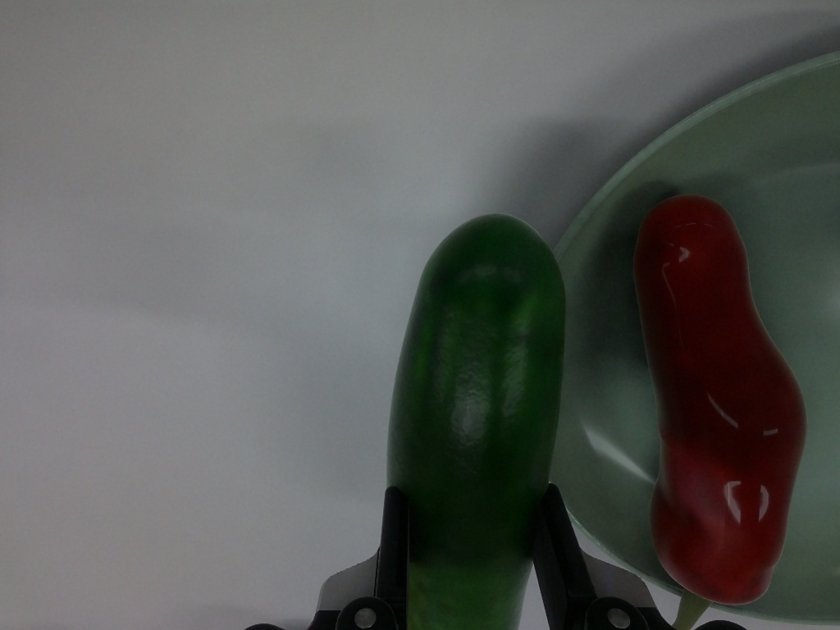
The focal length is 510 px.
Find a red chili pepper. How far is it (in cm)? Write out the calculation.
Location: (741, 515)
Edge pixels: (711, 198), (737, 604)
Span in the image = √((737 − 711)² + (604 − 198)²) = 407 px
Physical span ≈ 12.9 cm
Depth = focal length × physical span ÷ span in the image = 510 × 12.9 ÷ 407 = 16.2 cm
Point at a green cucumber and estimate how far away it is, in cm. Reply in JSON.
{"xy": [474, 434], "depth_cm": 12.0}
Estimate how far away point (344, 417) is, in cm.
23.2
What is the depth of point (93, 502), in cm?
28.4
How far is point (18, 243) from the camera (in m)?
0.228
